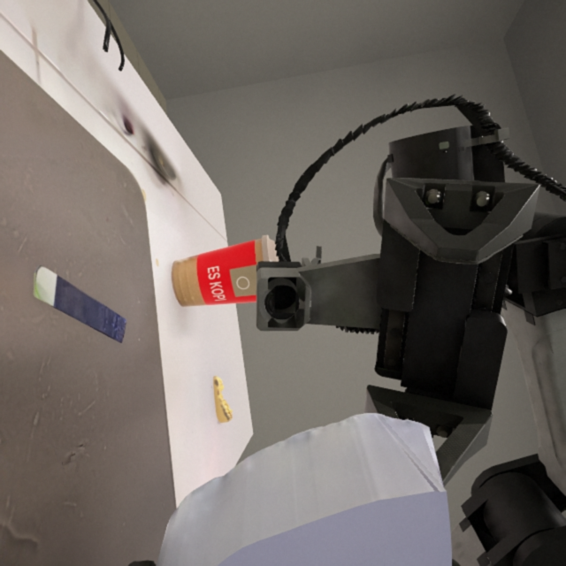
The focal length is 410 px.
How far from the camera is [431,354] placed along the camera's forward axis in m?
0.235

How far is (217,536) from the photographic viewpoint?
2.87 inches

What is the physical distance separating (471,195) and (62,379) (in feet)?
0.828

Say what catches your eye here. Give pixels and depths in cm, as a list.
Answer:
- dark blue strip (87, 307): 29.2 cm
- yellow denture arch (220, 406): 60.0 cm

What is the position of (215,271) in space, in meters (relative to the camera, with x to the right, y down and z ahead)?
(-0.080, -0.013, 0.483)

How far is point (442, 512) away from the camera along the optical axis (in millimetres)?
64

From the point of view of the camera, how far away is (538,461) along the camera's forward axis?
0.394m

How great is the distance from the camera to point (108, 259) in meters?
0.336

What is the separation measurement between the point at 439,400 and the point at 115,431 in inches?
9.04

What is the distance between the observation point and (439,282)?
222 mm

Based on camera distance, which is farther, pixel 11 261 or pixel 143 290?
pixel 143 290

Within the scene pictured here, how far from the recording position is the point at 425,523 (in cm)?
6.5

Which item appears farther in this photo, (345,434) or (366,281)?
(366,281)

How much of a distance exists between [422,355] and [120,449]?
0.231m

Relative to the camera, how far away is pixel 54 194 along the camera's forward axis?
27.4 centimetres

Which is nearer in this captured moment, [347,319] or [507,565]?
[347,319]

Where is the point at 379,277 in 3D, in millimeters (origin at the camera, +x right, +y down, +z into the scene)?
(54, -3, 228)

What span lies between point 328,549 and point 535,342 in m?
0.306
